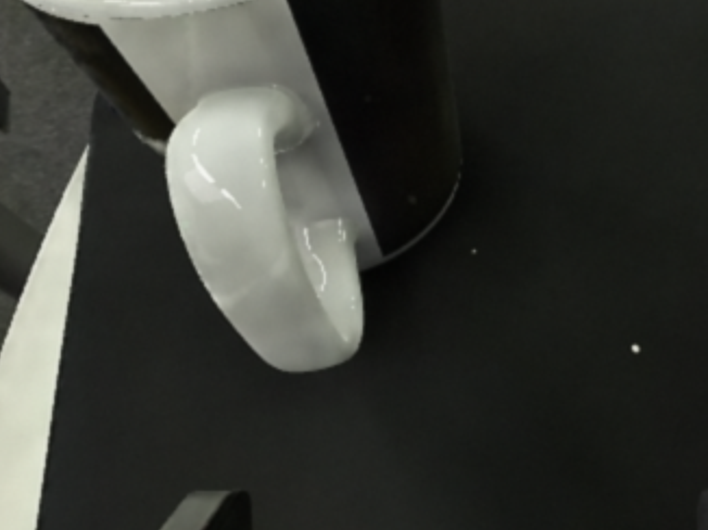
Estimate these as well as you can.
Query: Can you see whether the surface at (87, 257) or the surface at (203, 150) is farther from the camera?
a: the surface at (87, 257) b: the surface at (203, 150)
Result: a
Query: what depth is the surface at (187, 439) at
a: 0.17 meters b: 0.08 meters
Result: a
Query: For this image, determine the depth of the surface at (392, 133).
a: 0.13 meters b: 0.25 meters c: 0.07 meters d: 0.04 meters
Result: a
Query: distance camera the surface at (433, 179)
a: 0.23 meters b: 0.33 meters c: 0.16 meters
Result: c
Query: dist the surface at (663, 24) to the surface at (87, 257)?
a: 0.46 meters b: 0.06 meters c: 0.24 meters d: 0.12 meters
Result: c
